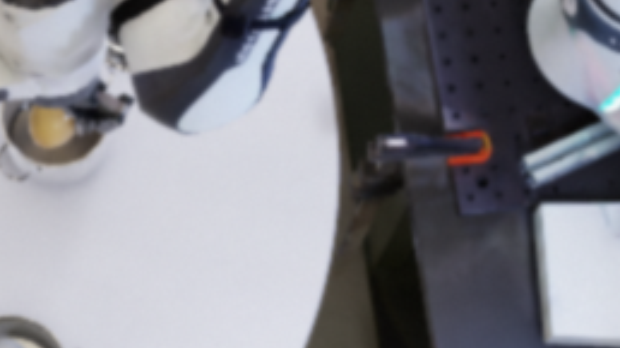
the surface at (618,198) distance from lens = 5.7ft
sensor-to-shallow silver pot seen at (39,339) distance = 5.5ft
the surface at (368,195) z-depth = 5.9ft
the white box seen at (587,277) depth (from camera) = 5.5ft
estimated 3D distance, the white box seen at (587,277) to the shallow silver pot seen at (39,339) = 1.6ft
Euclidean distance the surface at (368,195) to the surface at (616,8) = 1.1ft
